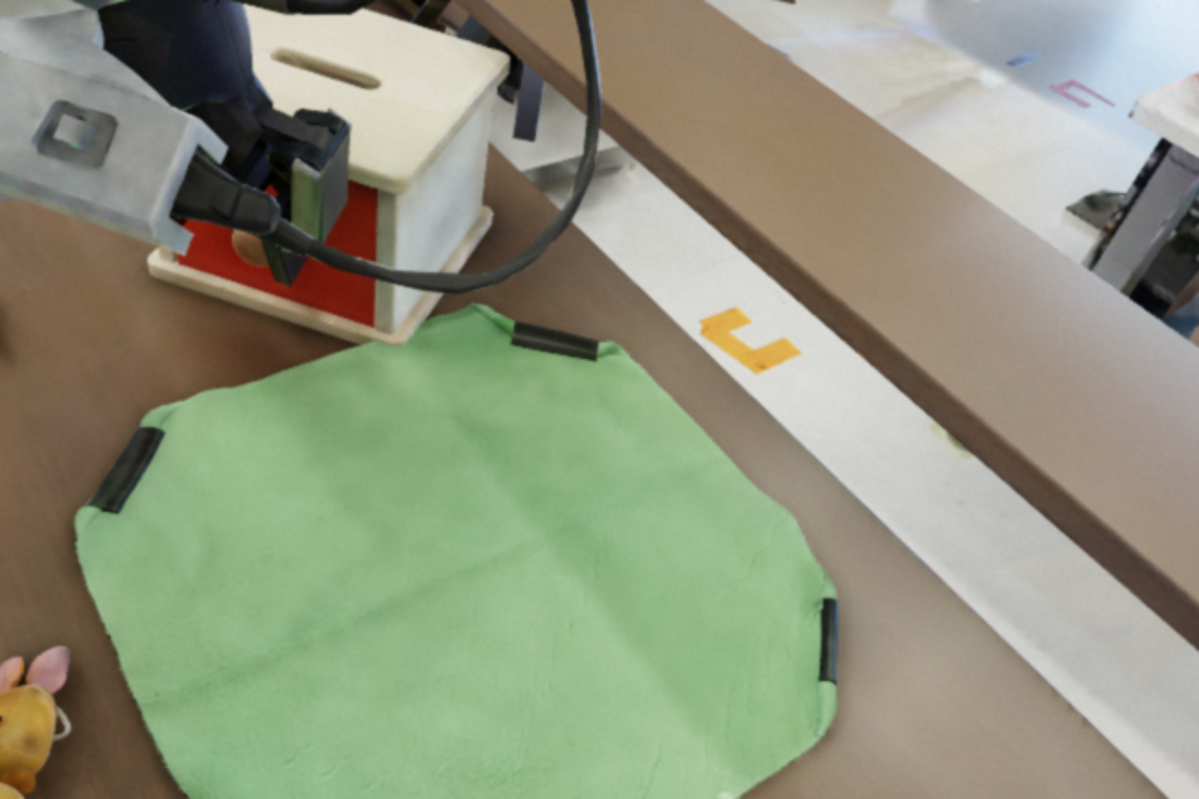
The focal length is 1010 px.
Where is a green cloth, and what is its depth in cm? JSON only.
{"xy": [503, 672], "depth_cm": 41.8}
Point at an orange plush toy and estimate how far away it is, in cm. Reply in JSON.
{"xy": [0, 759], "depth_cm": 33.1}
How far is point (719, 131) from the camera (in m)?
0.517
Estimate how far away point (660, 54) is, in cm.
56.9
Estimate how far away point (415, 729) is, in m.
0.393
